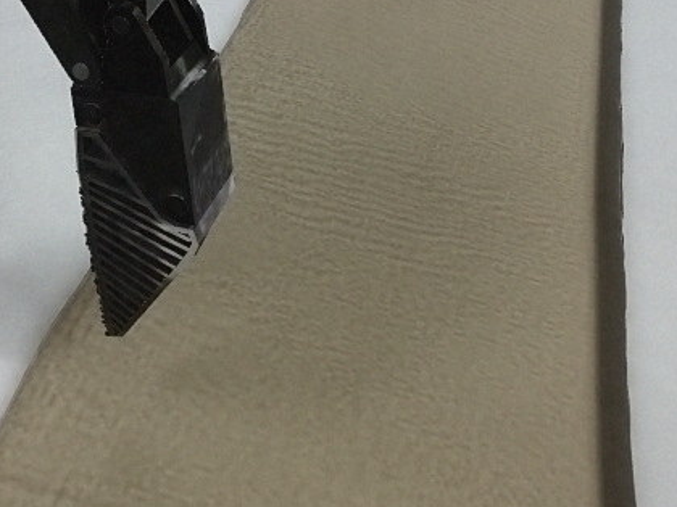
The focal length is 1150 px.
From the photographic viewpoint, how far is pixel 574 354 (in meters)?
0.36

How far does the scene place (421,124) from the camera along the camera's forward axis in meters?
0.45

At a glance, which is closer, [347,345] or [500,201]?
[347,345]

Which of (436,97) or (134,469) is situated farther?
(436,97)

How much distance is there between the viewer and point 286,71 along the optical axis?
0.46 meters

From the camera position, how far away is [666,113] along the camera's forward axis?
50.9 centimetres

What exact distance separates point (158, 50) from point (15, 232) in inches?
5.65

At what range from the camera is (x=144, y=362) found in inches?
12.31

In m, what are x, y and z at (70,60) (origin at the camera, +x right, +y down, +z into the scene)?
(-0.054, -0.039, 0.231)

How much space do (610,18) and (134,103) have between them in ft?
1.26

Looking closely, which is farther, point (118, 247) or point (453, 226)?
point (453, 226)

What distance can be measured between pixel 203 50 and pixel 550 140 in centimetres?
23.9

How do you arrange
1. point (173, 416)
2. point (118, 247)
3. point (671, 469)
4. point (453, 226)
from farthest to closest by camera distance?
point (453, 226) > point (671, 469) > point (173, 416) > point (118, 247)

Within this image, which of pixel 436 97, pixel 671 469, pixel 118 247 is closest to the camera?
pixel 118 247

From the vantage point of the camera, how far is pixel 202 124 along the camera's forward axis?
24.7 cm

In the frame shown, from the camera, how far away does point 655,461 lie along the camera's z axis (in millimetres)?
335

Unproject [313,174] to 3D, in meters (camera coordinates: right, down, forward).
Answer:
(-0.009, -0.028, 0.405)

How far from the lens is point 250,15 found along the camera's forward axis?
1.602ft

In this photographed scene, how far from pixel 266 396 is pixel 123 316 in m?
0.06

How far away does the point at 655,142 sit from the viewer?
19.14 inches

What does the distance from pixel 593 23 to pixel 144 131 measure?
36.9cm

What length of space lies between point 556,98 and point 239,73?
13.7cm

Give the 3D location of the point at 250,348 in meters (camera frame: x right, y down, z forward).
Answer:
(-0.025, 0.027, 0.328)
